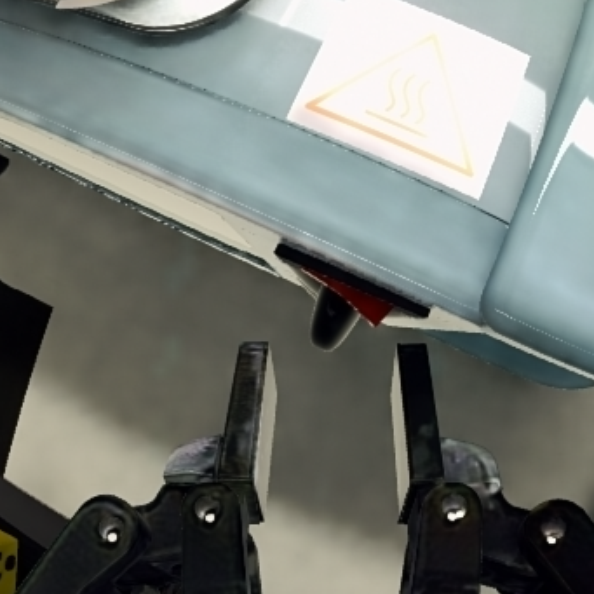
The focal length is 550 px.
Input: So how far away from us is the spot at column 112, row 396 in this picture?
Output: 294 mm.
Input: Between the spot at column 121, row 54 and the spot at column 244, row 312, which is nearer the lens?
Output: The spot at column 121, row 54.
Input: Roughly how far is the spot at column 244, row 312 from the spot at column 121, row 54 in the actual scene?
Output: 208 mm.
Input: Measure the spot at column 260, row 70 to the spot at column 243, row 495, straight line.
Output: 79 mm.
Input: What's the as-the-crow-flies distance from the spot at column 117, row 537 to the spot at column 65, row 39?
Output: 94 mm.
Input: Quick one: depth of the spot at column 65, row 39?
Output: 93 mm.
